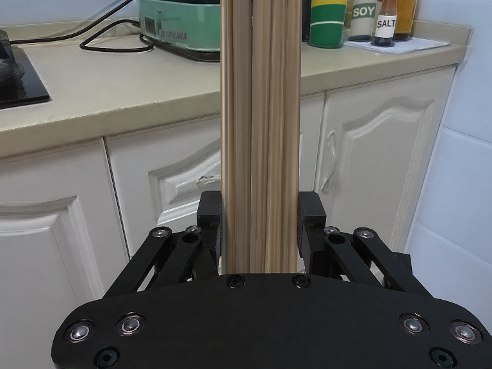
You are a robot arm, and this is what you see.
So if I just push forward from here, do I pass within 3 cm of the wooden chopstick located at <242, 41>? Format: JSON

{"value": false}

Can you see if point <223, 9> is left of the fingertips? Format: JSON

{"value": true}

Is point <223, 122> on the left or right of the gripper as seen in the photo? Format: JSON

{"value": "left"}

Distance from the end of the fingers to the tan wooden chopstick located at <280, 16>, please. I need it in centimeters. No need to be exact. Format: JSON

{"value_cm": 7}

